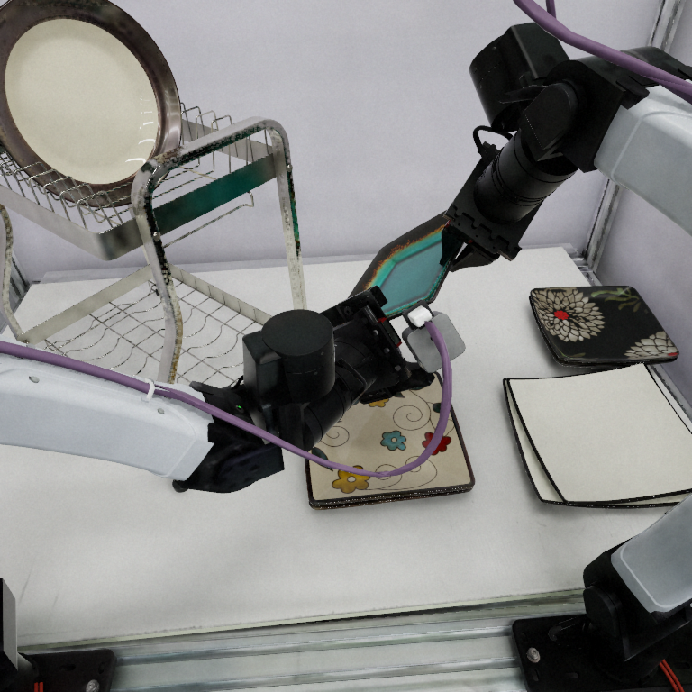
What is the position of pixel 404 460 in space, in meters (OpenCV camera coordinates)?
(0.078, 0.154, 0.721)

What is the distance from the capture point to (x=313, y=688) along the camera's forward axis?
0.540 meters

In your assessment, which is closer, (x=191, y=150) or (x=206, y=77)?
(x=191, y=150)

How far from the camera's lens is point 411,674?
1.823ft

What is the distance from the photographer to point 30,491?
0.724 meters

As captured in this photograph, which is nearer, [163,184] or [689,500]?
[689,500]

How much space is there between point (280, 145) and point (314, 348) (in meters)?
0.313

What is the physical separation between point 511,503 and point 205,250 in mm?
771

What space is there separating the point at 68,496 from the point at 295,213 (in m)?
0.480

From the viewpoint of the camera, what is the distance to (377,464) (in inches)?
28.25

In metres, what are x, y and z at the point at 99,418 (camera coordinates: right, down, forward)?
(-0.162, 0.048, 0.354)

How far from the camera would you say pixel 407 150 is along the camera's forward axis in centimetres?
100.3

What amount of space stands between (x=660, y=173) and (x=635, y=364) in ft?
1.860

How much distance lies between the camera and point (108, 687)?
0.533m

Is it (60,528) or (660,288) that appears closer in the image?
(60,528)

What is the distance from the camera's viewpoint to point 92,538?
0.671 m

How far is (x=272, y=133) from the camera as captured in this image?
1.984 feet

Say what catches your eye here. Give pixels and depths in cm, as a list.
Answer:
- white square plate (576,438): 74.2 cm
- black square plate (618,336): 89.5 cm
- silver metal dish rack (202,140): 53.3 cm
